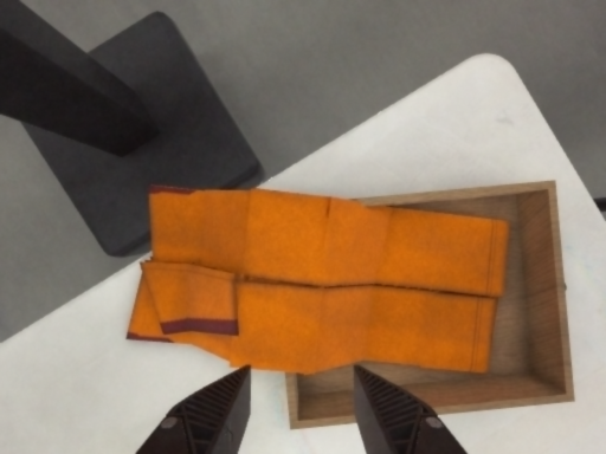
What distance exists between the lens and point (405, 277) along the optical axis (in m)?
0.25

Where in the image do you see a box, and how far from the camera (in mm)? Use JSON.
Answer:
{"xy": [522, 328], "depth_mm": 266}

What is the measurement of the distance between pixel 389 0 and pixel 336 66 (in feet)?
1.18

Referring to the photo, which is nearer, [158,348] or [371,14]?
[158,348]

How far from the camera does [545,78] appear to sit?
1021 millimetres

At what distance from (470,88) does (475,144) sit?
64 millimetres

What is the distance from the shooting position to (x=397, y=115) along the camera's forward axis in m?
0.27

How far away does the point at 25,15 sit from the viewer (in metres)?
0.42

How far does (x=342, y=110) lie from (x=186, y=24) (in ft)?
2.46

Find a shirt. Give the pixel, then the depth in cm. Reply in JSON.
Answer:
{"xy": [437, 267], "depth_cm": 25.4}

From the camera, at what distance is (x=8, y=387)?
0.871 ft

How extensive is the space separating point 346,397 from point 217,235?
0.711ft

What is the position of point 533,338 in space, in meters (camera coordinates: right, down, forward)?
(0.249, 0.121, 0.260)

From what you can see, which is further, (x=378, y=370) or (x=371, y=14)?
(x=371, y=14)

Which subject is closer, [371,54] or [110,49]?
[110,49]

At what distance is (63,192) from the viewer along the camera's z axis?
101.3 centimetres

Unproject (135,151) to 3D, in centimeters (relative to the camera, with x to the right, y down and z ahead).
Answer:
(-51.5, -23.1, 74.0)

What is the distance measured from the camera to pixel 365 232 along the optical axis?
0.768 feet

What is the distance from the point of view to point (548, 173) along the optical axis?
270mm
